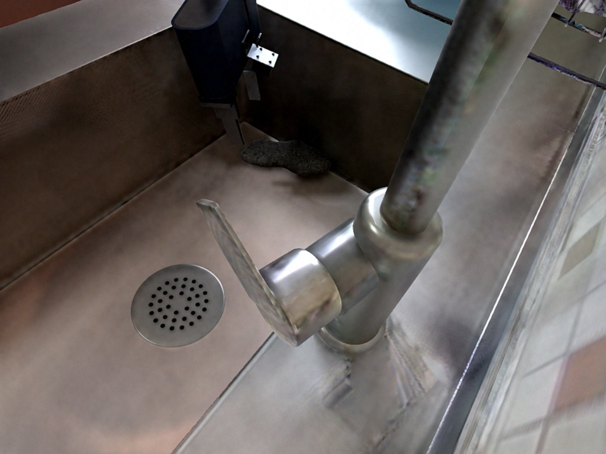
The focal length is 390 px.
Now determine: the chrome tap handle seen at <294, 291> or the dark grey scrubber seen at <261, 152>, which is farther from the camera?
A: the chrome tap handle
B: the dark grey scrubber
B: the dark grey scrubber
does the camera sit more than 100 millimetres from the wire rack seen at <591, 83>
A: No
B: Yes
B: Yes
what's the real distance the point at <402, 135> to the chrome tap handle seen at <294, 291>
A: 142 millimetres
B: 725 millimetres
C: 421 millimetres
D: 245 millimetres
C: 421 millimetres
